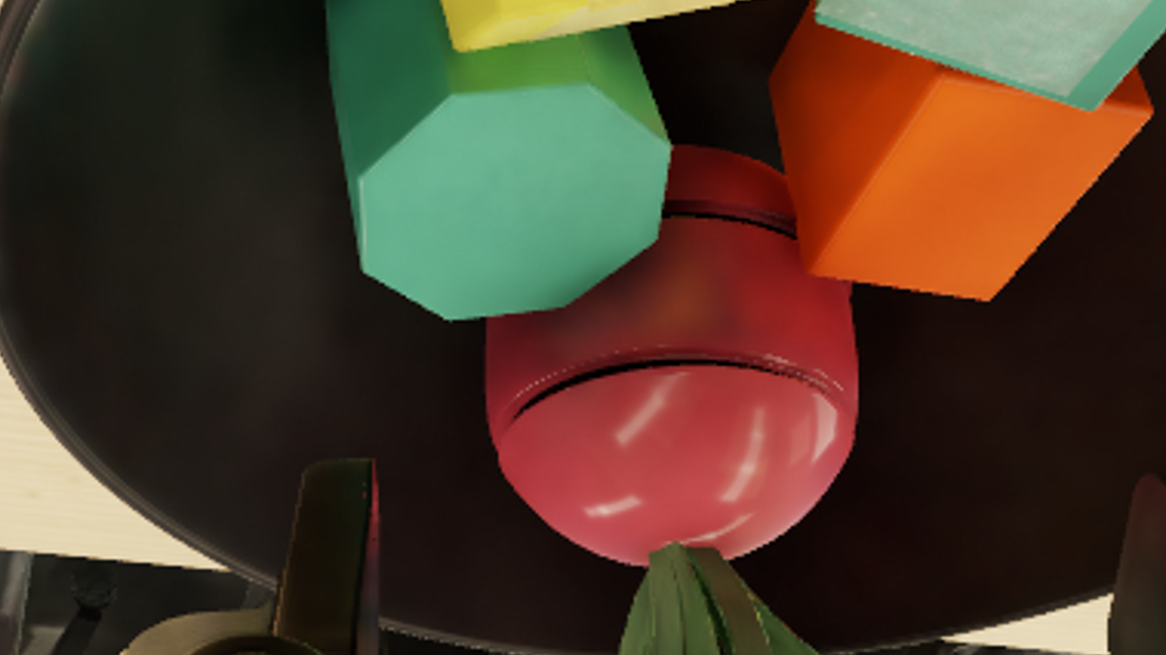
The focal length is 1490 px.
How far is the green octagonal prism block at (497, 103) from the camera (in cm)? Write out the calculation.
Physical size ≈ 3.7 cm
Edge pixels: (338, 130), (645, 79)
Size in the image = √((645 - 338)² + (130 - 79)²) = 311 px
Depth = focal length · physical size / size in the image = 1490 · 3.7 / 311 = 17.7 cm
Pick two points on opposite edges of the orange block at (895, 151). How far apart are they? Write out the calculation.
Physical size ≈ 4.2 cm
Edge pixels: (775, 124), (1082, 195)
Size in the image = √((1082 - 775)² + (195 - 124)²) = 315 px
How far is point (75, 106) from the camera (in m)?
0.163
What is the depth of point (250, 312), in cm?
20.9
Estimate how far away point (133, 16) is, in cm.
16.8
